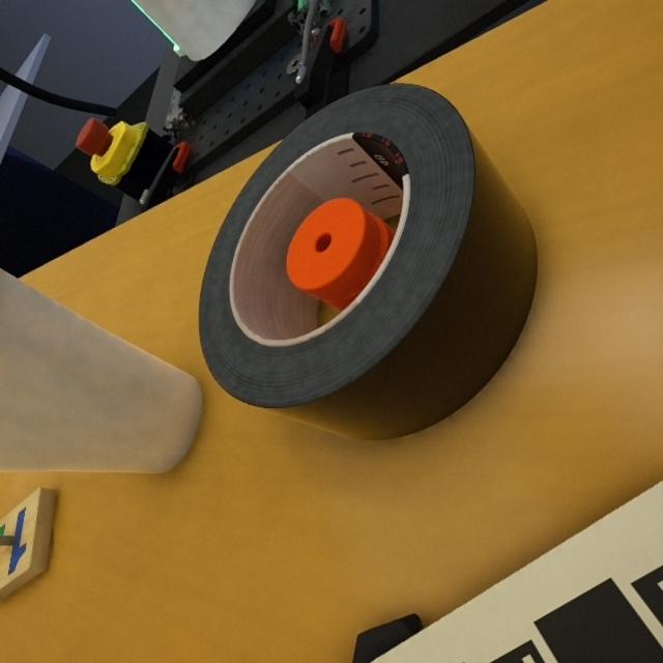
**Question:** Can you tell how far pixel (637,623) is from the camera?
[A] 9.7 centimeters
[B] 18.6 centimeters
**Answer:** A

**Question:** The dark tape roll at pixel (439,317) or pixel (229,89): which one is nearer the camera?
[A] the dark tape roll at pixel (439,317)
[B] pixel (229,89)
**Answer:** A

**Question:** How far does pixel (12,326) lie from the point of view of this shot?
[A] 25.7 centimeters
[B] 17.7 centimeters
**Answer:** B

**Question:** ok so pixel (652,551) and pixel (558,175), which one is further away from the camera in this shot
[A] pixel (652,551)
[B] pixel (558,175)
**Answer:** B

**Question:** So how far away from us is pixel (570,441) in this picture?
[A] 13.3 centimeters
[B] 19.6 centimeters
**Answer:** A

